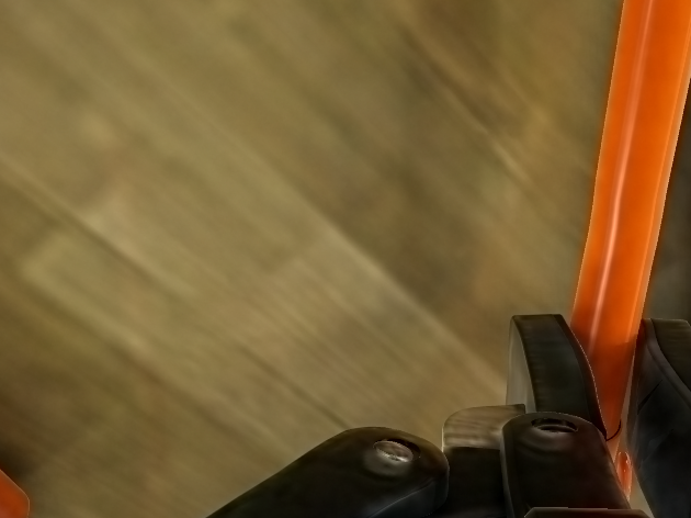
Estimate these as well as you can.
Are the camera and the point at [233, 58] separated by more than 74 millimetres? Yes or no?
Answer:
yes
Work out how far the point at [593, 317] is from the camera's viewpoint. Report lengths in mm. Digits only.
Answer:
158
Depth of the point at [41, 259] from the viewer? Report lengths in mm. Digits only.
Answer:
173
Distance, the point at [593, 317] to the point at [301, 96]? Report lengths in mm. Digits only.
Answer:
52
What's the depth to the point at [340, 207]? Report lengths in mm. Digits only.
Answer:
174
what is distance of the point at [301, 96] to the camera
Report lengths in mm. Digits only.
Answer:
162
